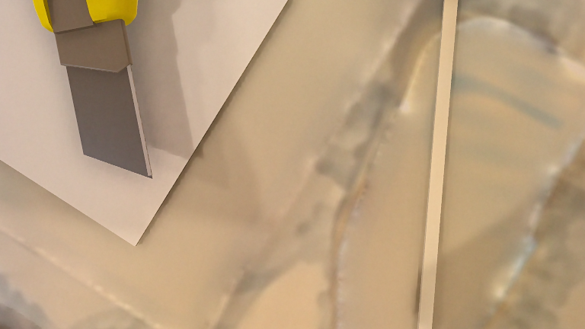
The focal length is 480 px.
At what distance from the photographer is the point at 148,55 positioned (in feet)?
0.47

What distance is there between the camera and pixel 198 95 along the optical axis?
0.468ft

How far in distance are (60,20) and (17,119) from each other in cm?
3.7

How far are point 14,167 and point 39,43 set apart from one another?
0.04 metres

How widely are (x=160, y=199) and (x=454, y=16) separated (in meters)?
0.10

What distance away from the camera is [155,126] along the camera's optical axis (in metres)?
0.14

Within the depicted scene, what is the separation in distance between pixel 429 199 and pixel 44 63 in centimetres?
12.2

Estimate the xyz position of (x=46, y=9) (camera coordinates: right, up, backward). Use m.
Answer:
(-0.065, 0.041, -0.126)

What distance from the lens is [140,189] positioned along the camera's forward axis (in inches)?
5.70

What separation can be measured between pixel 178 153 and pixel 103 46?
3.6 centimetres

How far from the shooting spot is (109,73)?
131 mm

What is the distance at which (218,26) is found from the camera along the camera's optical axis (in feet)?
0.46

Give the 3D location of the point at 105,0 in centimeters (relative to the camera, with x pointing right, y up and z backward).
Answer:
(-4.9, 4.3, -12.5)

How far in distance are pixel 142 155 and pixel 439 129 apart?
3.36 inches

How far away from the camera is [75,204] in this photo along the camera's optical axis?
14.6cm

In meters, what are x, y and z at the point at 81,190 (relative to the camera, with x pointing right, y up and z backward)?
(-0.064, -0.008, -0.145)

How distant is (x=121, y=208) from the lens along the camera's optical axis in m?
0.14

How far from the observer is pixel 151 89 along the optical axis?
14.3 centimetres
